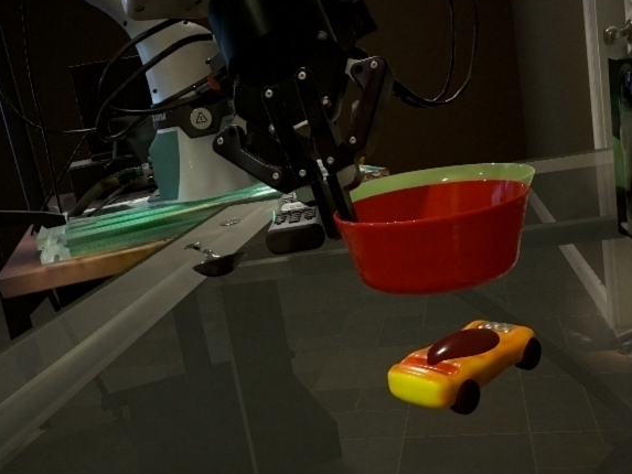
What's the distance to the red bowl at <421, 240> from the camera position? (in cm) -> 37.1 centimetres
depth from camera for the silver spoon at <203, 268>
(in cm) -> 49.7 centimetres
what depth is the surface at <425, 240> at
(in cm) -> 37.0 centimetres
distance camera the yellow toy car at <474, 346>
(in cm) -> 26.0 centimetres
What is the Euclidean distance between the surface at <35, 164> and the silver spoon at <203, 268>? (in cm) -> 79.7 centimetres
